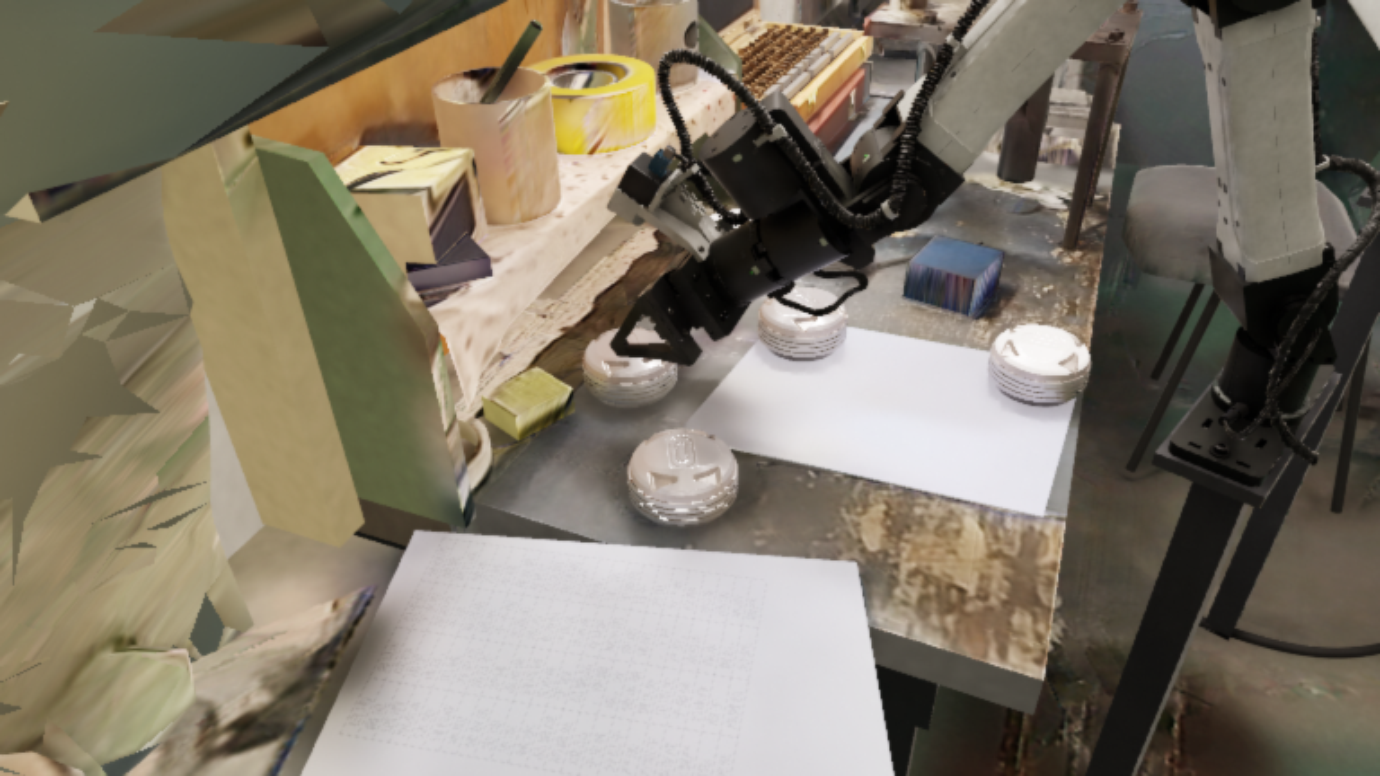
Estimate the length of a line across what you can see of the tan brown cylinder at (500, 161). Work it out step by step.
Real span ≈ 13.2 cm
Edges: (487, 66), (509, 224)
Apparent span = √((509 - 487)² + (224 - 66)²) = 160 px
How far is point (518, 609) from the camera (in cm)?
66.0
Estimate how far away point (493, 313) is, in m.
0.690
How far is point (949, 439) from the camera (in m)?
0.793
